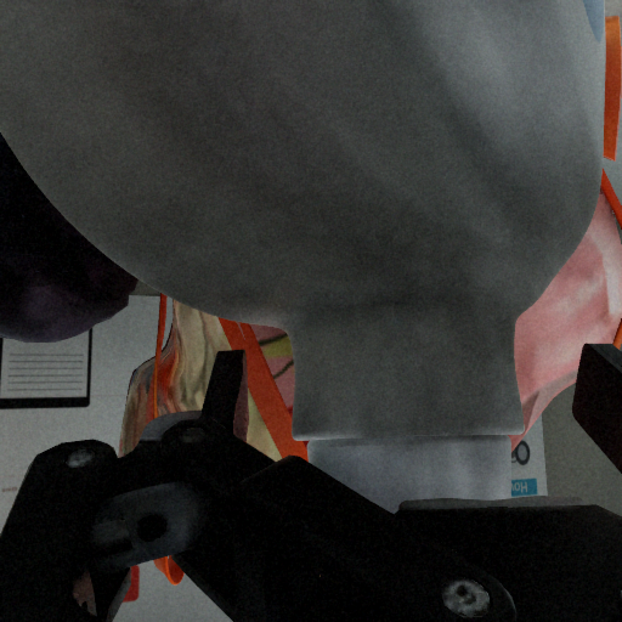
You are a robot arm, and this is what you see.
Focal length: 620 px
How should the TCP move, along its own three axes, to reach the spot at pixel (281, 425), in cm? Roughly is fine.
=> Move the gripper 3 cm to the left, 4 cm down and 3 cm forward.
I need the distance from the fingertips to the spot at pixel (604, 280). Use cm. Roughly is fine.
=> The gap is 14 cm.
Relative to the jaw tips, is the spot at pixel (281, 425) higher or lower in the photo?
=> In the photo, the spot at pixel (281, 425) appears lower than the jaw tips.
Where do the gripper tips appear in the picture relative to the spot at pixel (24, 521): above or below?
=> The gripper tips appear above the spot at pixel (24, 521) in the picture.
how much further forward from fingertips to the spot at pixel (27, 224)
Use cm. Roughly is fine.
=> Still 18 cm.
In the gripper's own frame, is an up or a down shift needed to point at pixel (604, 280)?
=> To aim directly at pixel (604, 280), the end effector must shift, in its own frame, down.
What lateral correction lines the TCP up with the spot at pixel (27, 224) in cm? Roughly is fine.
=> Best guess: 17 cm to the left.
